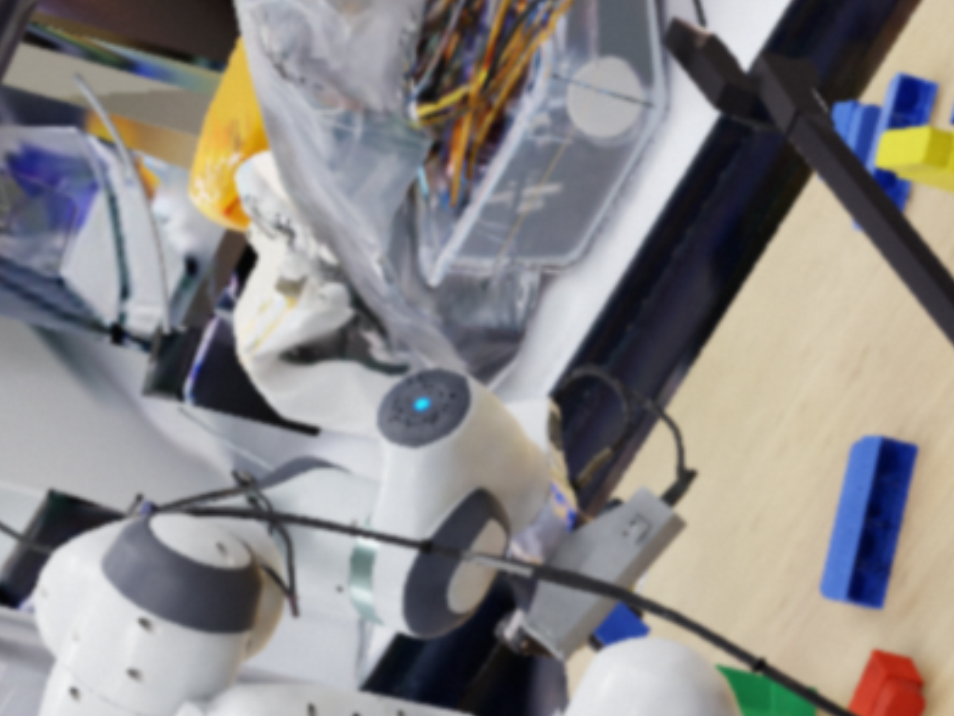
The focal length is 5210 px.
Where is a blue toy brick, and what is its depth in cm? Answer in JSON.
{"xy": [870, 532], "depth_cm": 393.6}
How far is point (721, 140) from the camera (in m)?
4.376
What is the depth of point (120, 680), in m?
3.224
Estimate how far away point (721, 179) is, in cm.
443.5
